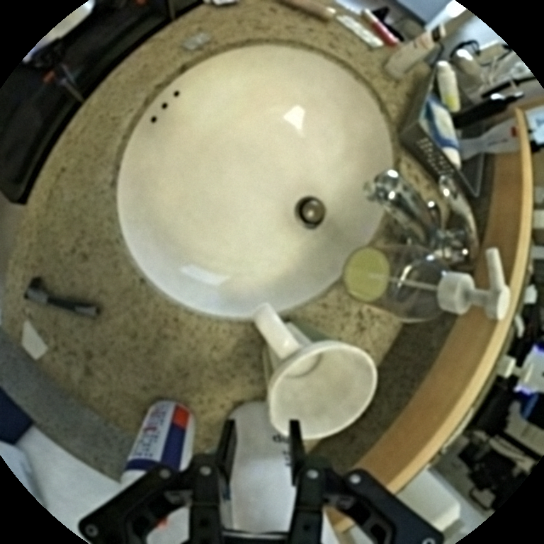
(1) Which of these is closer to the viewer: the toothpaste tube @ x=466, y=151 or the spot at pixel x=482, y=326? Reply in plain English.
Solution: It's the spot at pixel x=482, y=326.
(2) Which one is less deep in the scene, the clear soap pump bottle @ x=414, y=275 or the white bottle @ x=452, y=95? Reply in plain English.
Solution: The clear soap pump bottle, it seems.
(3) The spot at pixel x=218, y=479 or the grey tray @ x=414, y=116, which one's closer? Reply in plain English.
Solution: The spot at pixel x=218, y=479 sits closer.
